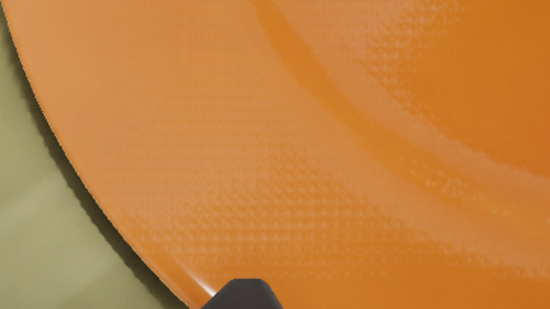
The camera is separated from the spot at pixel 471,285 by 169 mm.
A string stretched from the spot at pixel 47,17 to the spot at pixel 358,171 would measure 55 mm.
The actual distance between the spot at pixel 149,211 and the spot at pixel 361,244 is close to 33 mm.
